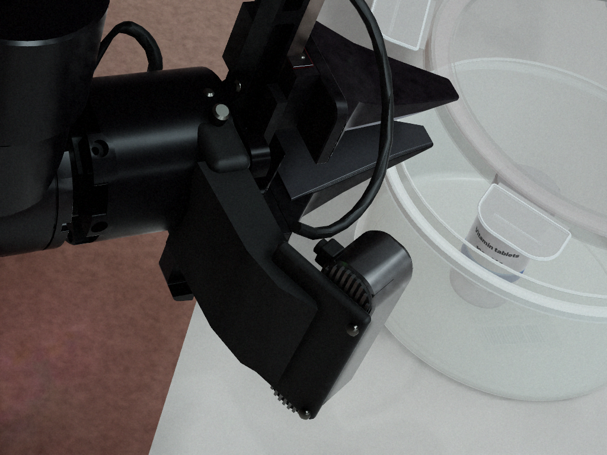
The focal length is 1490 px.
The z-distance from the camera to the point at <151, 137> is 0.50 m.
The z-distance from the camera to the point at <169, 108> is 0.51 m.
The z-distance from the camera to the point at <344, 382> is 0.53 m.
The z-distance from the camera to the point at <434, 371> is 0.66 m.
The z-distance from the camera to the point at <520, 439> is 0.64 m.
The z-distance from the camera to the point at <186, 130> is 0.51 m.
The estimated depth of the point at <229, 339> from the camera is 0.51 m.
